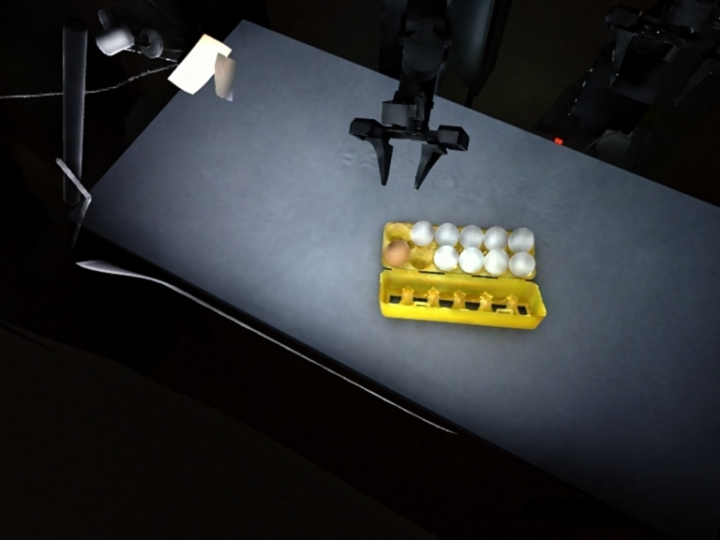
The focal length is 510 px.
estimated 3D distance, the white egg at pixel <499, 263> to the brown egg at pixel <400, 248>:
0.17 metres.
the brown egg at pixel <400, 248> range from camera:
0.86 metres.
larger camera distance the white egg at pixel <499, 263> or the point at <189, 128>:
The point at <189, 128>.
